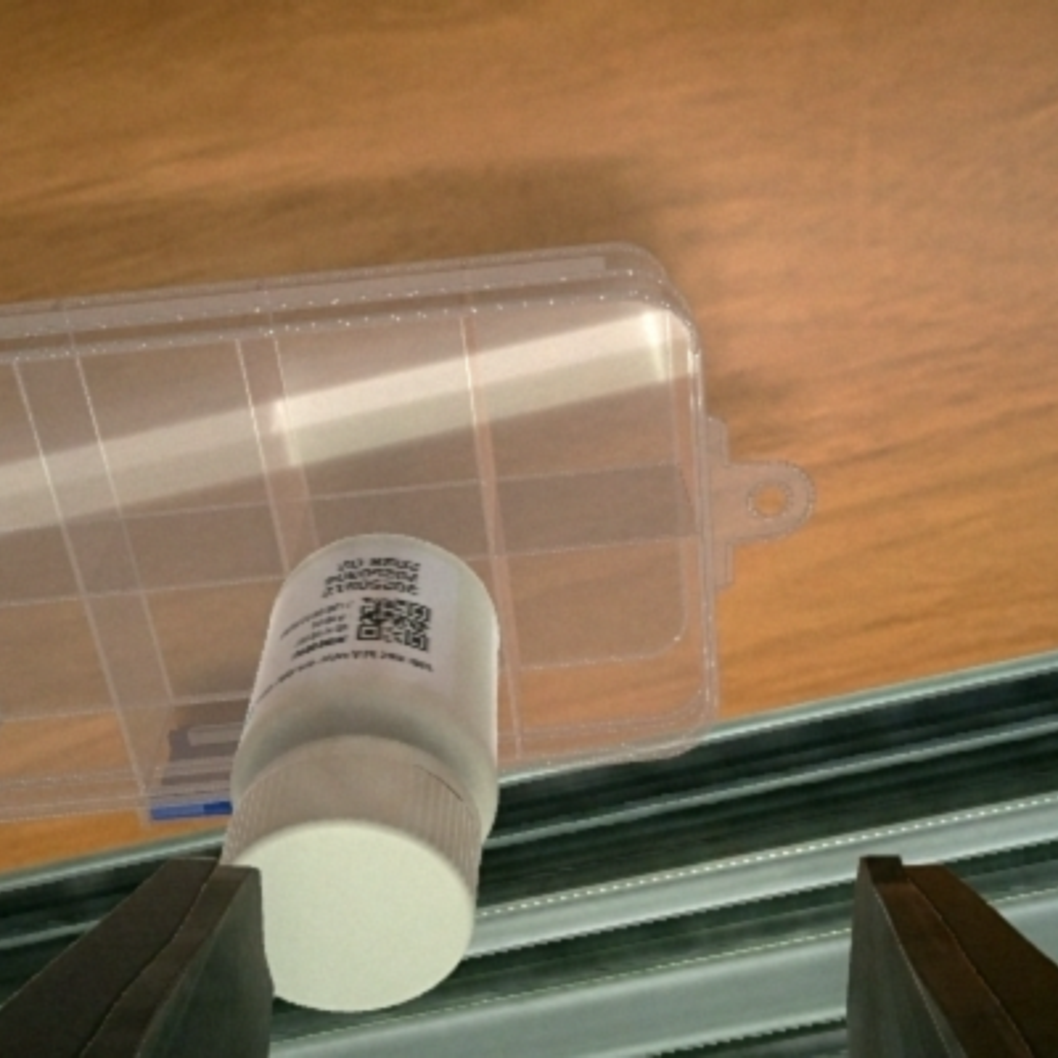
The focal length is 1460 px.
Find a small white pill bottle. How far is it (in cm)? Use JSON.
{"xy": [368, 657], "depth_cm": 14.8}
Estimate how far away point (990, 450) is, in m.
0.194
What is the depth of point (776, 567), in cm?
20.2
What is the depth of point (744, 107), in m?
0.170
